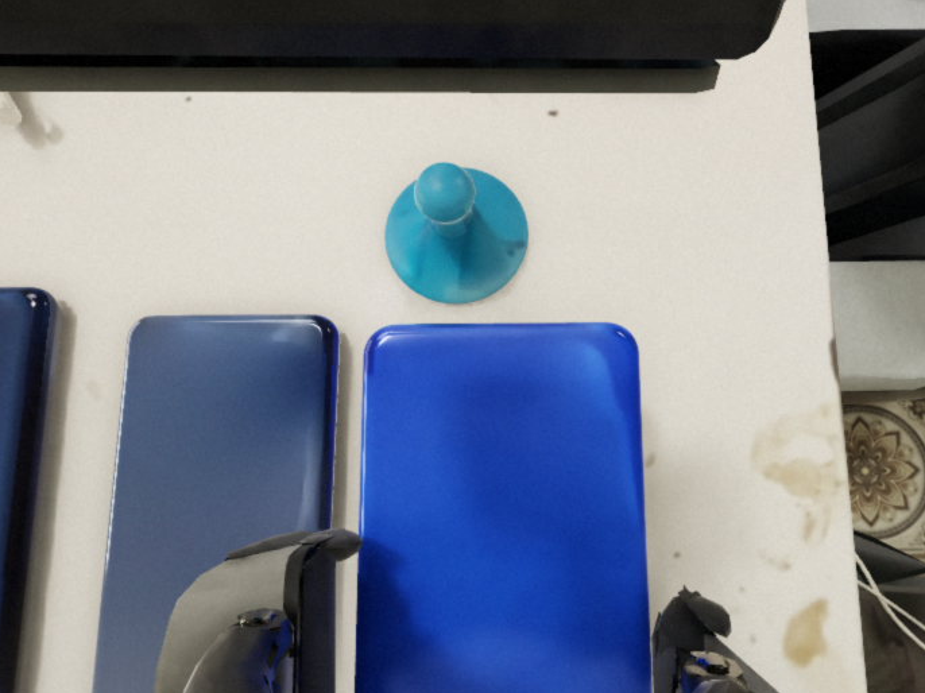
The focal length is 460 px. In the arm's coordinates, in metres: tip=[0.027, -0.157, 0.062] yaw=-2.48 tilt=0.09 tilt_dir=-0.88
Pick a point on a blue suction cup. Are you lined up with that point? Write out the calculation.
Blue suction cup: pixel (471, 246)
Spot straight below the gripper: (506, 582)
Gap right in the image ≈ -0.014 m
Gap up in the image ≈ 0.121 m
Image right, in the arm's axes = (cos(yaw), sin(yaw)) = (cos(-2.48), sin(-2.48)) = (-0.789, -0.614)
Image up, in the arm's axes = (-sin(yaw), cos(yaw)) = (0.614, -0.789)
Move = gap right · image right + gap up · image up = -0.014 · (-0.789, -0.614) + 0.121 · (0.614, -0.789) = (0.085, -0.087) m
Target = tip + move = (0.027, -0.157) + (0.085, -0.087) = (0.112, -0.244) m
Distance to move = √(0.085² + (-0.087)²) = 0.122 m
Lined up (within 0.02 m)? 0.122 ≥ 0.02, so no
